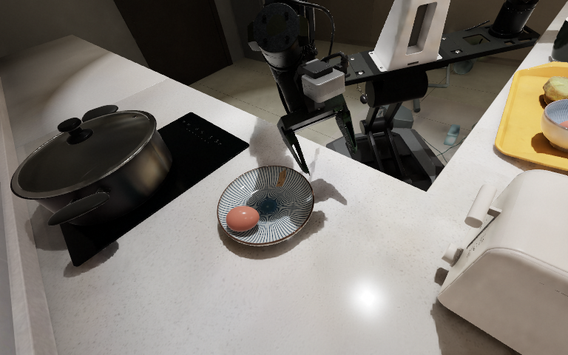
1. Let me check the distance from the cookware seen at (81, 143) to the point at (376, 137). A rough figure will do.
The cookware seen at (81, 143) and the point at (376, 137) sit about 1.41m from each other.
2. Let me check the distance from the cooking pot seen at (155, 159) to the brown egg seen at (239, 222). A rough figure will do.
The cooking pot seen at (155, 159) and the brown egg seen at (239, 222) sit about 0.26m from each other.
3. Let me check the distance from the point at (418, 152) to the point at (28, 201). A rough figure will do.
The point at (418, 152) and the point at (28, 201) sit about 1.53m from each other.
4. Let me check the distance from the point at (260, 142) to the point at (208, 258). A rough figure will do.
The point at (260, 142) and the point at (208, 258) sit about 0.32m from each other.
5. Let me check the distance from the point at (160, 222) to the point at (270, 305). A rough figure will do.
The point at (160, 222) and the point at (270, 305) sit about 0.29m from each other.
6. What's the distance to the cookware seen at (81, 143) from the camera position? A rough figure will do.
Looking through the camera, the cookware seen at (81, 143) is about 0.48m away.
7. what depth is the point at (28, 201) at
A rough figure will do.
Seen from the camera, the point at (28, 201) lies at a depth of 0.61m.
8. Which of these two is further from the camera: the brown egg seen at (239, 222), the cooking pot seen at (155, 159)?
Checking the brown egg seen at (239, 222) against the cooking pot seen at (155, 159), the farther from the camera turns out to be the cooking pot.
